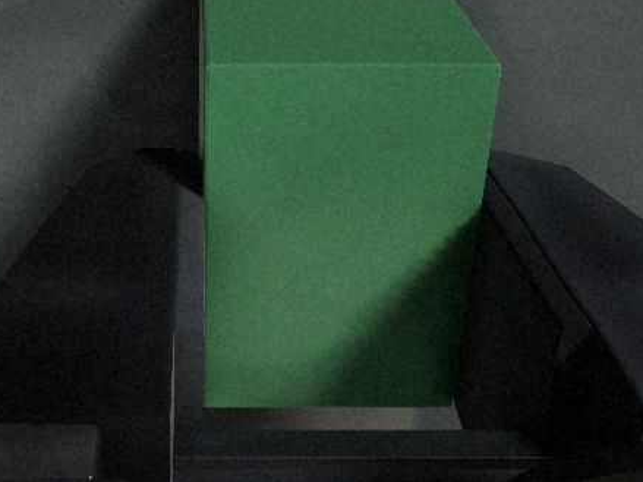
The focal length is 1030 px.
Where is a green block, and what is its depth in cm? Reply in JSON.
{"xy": [306, 258], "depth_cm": 9.8}
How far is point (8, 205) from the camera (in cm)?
14.3
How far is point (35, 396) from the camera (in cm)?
6.7
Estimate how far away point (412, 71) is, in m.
0.090
